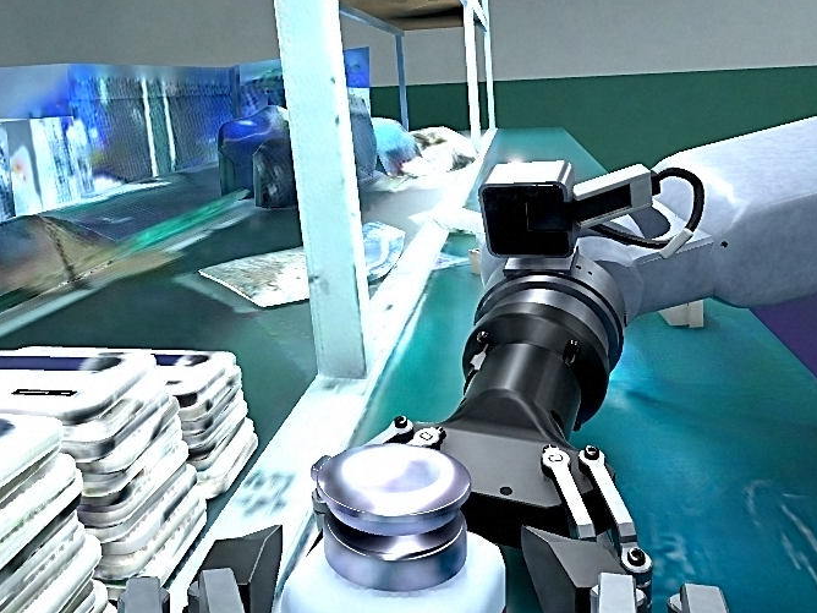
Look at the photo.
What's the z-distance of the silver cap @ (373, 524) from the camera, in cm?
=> 20.8cm
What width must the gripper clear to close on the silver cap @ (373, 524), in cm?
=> 3.9cm
